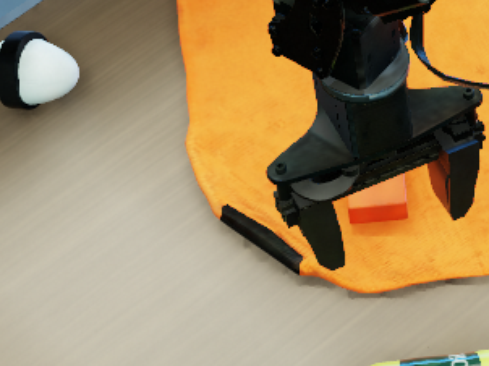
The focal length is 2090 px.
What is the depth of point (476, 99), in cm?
91.7
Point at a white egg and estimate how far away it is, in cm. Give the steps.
Position in the image: (31, 73)
Edge pixels: (6, 38), (45, 101)
Size in pixels = sqrt((45 - 6)^2 + (101 - 38)^2) = 74 px
True size: about 3.8 cm
Distance = focal length * true size / size in pixels = 2090 * 3.8 / 74 = 107.3 cm
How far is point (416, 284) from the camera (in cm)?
101.8
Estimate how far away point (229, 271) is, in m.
1.030
